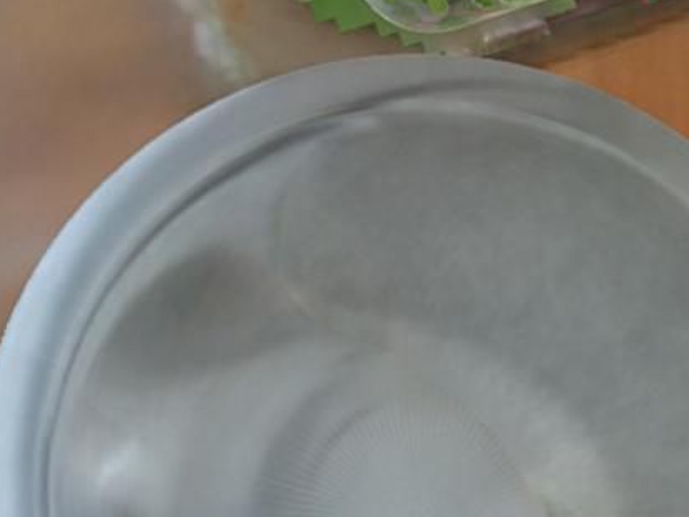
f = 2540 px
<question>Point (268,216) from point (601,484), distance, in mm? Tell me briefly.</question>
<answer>Close to 180 mm.</answer>
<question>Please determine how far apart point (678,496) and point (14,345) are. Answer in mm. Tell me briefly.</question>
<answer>~287 mm</answer>
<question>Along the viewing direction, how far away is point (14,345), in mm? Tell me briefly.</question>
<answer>Approximately 984 mm.</answer>
